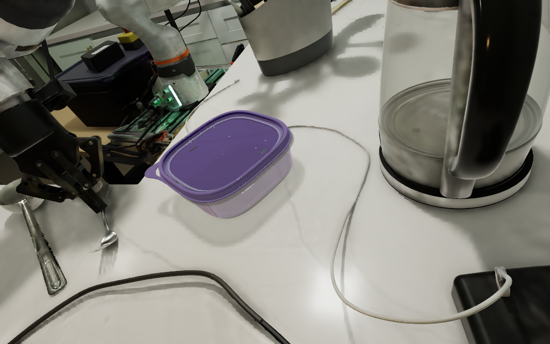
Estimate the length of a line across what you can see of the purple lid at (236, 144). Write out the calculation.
True span ≈ 16.7 cm
Edges: (175, 190), (273, 117)
Span in pixels = √((273 − 175)² + (190 − 117)²) = 122 px
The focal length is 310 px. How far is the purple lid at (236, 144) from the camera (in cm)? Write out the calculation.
Distance = focal length × true span ÷ span in pixels = 310 × 16.7 ÷ 122 = 42.4 cm
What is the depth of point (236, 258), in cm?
35.7
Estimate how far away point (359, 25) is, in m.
0.77
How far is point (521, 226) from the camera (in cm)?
29.3
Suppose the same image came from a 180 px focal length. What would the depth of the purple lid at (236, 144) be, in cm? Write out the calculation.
Distance = focal length × true span ÷ span in pixels = 180 × 16.7 ÷ 122 = 24.6 cm
